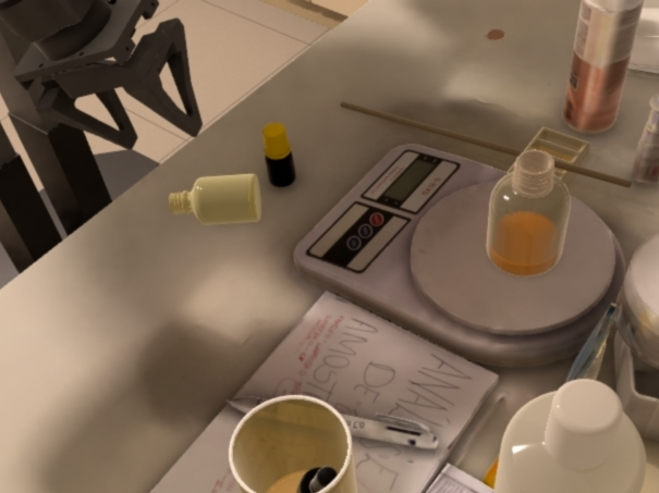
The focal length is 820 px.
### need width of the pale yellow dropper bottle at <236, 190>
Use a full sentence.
The pale yellow dropper bottle at <236, 190> is roughly 3.9 cm across.

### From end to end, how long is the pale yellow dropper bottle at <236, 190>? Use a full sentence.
In the real world, the longest dimension of the pale yellow dropper bottle at <236, 190> is about 7.6 cm.

